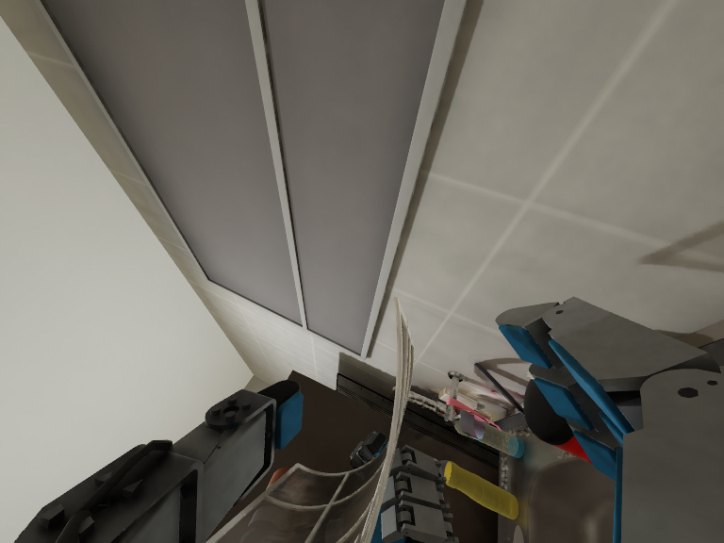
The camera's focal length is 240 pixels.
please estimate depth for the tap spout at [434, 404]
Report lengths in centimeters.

59.1 centimeters.

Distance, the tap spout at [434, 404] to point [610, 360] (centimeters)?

61.0 centimeters.

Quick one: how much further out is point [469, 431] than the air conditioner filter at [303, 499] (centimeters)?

34.7 centimeters.

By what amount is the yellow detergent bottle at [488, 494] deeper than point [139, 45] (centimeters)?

20.6 centimeters.

